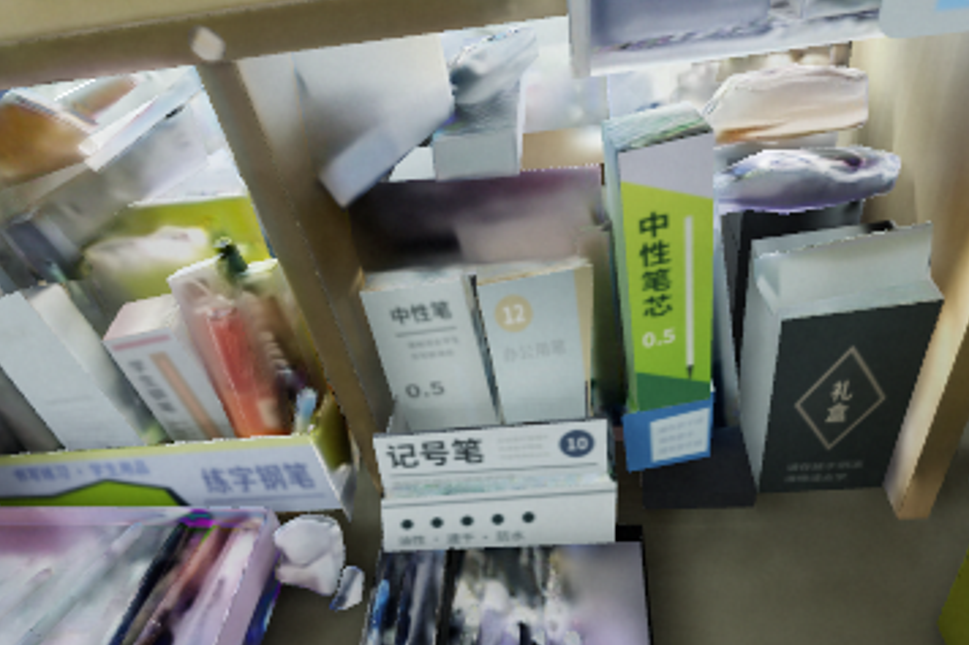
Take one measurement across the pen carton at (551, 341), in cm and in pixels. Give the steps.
Real span ≈ 6.1 cm
Edges: (487, 345), (590, 339)
Span in pixels = √((590 - 487)² + (345 - 339)²) = 103 px
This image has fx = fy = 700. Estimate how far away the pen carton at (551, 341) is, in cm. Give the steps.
Depth = focal length · real span / span in pixels = 700 · 6.1 / 103 = 41.5 cm
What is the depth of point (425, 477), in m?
0.42
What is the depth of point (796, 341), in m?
0.38
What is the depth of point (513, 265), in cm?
38.9
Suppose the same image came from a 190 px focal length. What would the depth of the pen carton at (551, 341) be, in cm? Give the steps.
Depth = focal length · real span / span in pixels = 190 · 6.1 / 103 = 11.3 cm
